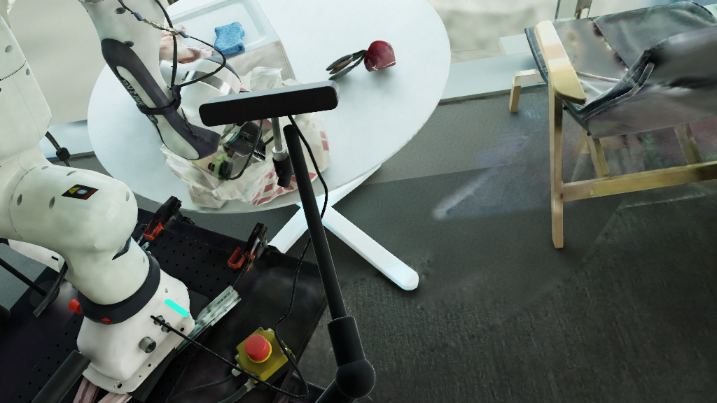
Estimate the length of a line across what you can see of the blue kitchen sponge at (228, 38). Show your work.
Real size ≈ 7.2 cm
Edges: (215, 42), (244, 34)
Size in the image = sqrt((244 - 215)^2 + (42 - 34)^2) = 30 px
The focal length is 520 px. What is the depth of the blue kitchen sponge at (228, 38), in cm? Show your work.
Depth = focal length * real size / size in the image = 520 * 7.2 / 30 = 124.8 cm
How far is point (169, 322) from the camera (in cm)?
91.5
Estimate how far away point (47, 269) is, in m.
1.105
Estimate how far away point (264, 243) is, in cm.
108.6
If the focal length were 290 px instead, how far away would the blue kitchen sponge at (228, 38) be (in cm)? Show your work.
Depth = focal length * real size / size in the image = 290 * 7.2 / 30 = 69.6 cm
